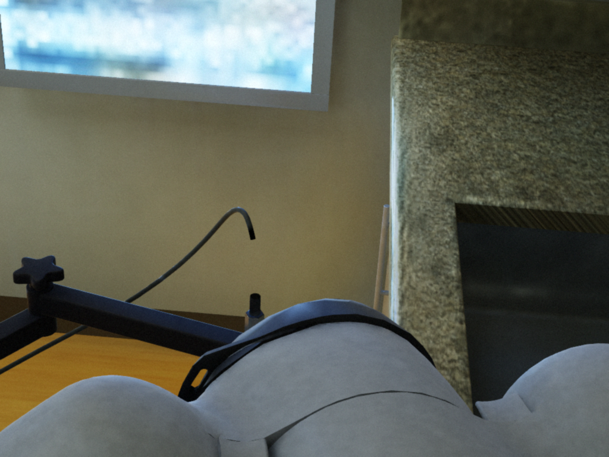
(1) Distance of the spot at pixel (383, 25) from the lens?
(1) 7.4 feet
(2) 11.5 feet
Solution: 1
(2) Estimate how far the spot at pixel (191, 103) lies from the spot at pixel (453, 306) in the physical scene.
(1) 1.7 feet
(2) 3.7 feet
Solution: 2
(3) From where this photo was taken, how far away is the spot at pixel (534, 105)?
(1) 2.2 feet
(2) 3.2 feet
(3) 4.6 feet
(4) 6.6 feet
Solution: 4
(4) Please tell me the depth of the spot at pixel (191, 103) as seen from the camera.
(1) 7.9 feet
(2) 2.6 feet
(3) 13.7 feet
(4) 4.5 feet
Solution: 1
(5) Tell me how far it is between the spot at pixel (450, 191) and the spot at pixel (534, 105).
(1) 0.4 feet
(2) 2.5 feet
(3) 0.7 feet
(4) 1.3 feet
Solution: 4
(6) I need to know: is the spot at pixel (453, 306) over 9 feet from the camera?
(1) Yes
(2) No
Solution: 2
(7) The spot at pixel (429, 136) and the spot at pixel (510, 322): distance?
(1) 3.9 feet
(2) 1.2 feet
(3) 7.1 feet
(4) 2.1 feet
Solution: 2
(8) How far is the spot at pixel (450, 191) from where the picture was taken?
(1) 18.6 feet
(2) 5.6 feet
(3) 3.1 feet
(4) 10.2 feet
Solution: 2
